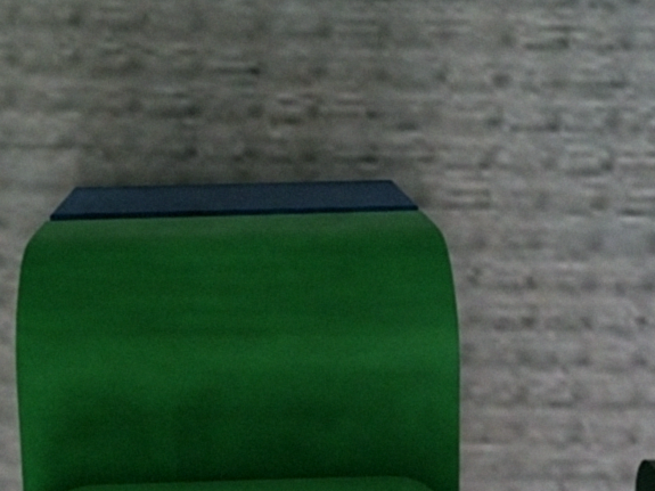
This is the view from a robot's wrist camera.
1. Between the point at x=631, y=107 and the point at x=203, y=390, which is further from where the shot was taken?
The point at x=631, y=107.
2. Farther one, the point at x=111, y=476 or the point at x=621, y=112?
The point at x=621, y=112.
3. At what distance from the camera does the point at x=621, y=109 appear?
10.7 inches.
4. Give me the range from the camera to the point at x=545, y=453.
11.1 inches.
5. the camera and the point at x=222, y=186 more than 20 inches apart? Yes or no?
No.
